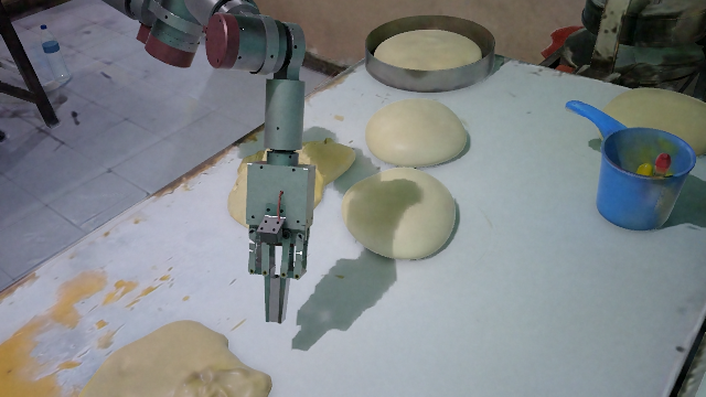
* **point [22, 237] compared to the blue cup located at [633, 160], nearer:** The blue cup located at [633, 160].
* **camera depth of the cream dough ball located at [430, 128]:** 49 inches.
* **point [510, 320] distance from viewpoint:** 37 inches.
